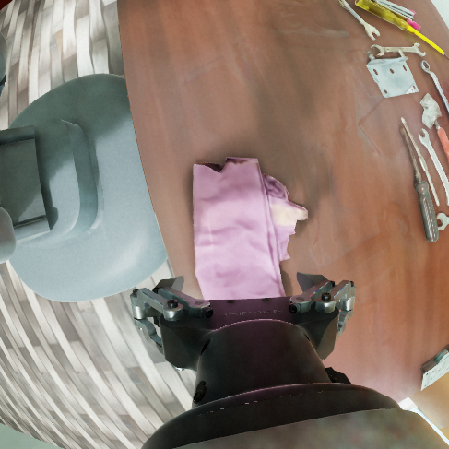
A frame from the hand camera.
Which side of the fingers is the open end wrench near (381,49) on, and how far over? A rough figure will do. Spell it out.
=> right by twenty centimetres
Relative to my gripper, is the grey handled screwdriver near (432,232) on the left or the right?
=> right
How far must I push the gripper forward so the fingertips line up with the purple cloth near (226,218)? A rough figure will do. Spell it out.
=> two centimetres
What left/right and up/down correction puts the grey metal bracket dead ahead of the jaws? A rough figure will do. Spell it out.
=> right by twenty centimetres and up by twenty-four centimetres
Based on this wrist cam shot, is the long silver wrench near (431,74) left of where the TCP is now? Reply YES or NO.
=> NO
